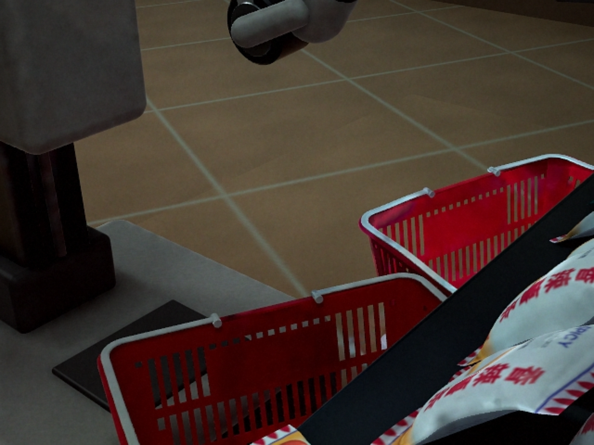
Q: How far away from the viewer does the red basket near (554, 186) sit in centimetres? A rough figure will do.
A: 122 centimetres
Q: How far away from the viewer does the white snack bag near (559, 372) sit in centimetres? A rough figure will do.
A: 46 centimetres
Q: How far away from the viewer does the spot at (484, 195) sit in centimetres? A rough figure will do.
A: 116 centimetres
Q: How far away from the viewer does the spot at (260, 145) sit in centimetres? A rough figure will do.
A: 214 centimetres
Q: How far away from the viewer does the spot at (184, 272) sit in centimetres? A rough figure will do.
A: 123 centimetres
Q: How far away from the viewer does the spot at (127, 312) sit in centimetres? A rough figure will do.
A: 114 centimetres
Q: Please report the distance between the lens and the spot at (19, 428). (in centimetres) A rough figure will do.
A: 94 centimetres
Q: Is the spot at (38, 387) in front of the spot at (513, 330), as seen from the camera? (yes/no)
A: No
